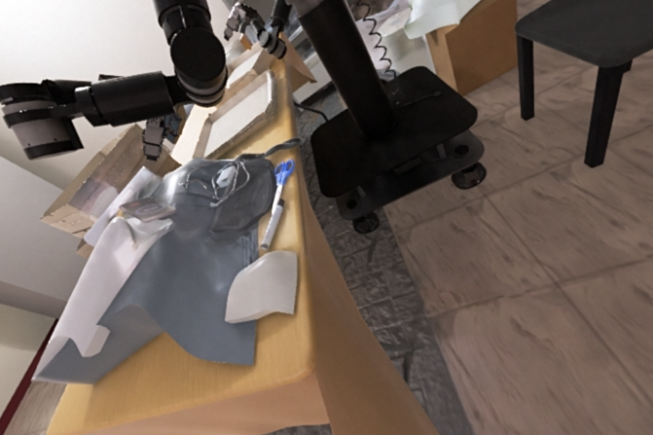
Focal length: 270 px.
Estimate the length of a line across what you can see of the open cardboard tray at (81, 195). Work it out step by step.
Physical size ≈ 43.3 cm
Edge pixels: (51, 224), (138, 125)
Size in pixels = sqrt((138 - 51)^2 + (224 - 125)^2) = 132 px
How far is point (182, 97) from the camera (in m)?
0.47
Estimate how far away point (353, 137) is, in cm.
123.2
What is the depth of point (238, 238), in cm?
59.6
